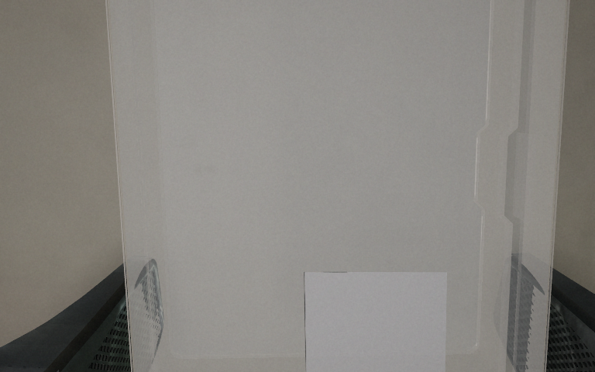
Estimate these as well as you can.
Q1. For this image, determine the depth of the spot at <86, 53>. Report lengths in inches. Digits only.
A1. 5.9

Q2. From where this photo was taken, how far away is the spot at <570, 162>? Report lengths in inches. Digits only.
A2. 6.1

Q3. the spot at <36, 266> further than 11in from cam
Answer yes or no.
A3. no

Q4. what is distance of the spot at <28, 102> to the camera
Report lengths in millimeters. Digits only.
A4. 151

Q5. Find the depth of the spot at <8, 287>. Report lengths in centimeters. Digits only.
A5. 16.0

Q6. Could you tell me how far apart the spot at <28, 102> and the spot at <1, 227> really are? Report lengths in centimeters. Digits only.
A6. 4.0

